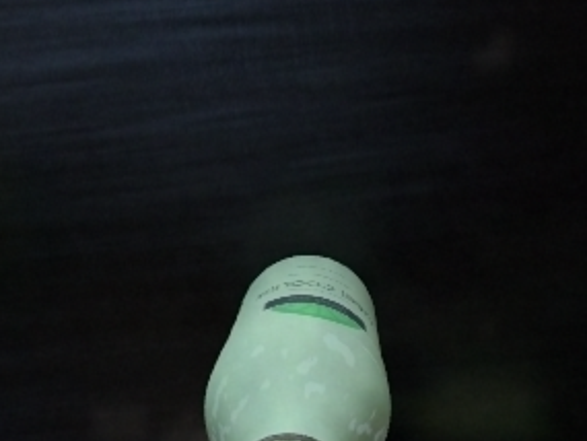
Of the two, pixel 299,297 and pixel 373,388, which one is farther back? pixel 299,297
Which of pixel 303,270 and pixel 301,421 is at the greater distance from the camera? pixel 303,270
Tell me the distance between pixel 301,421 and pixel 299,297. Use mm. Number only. 66
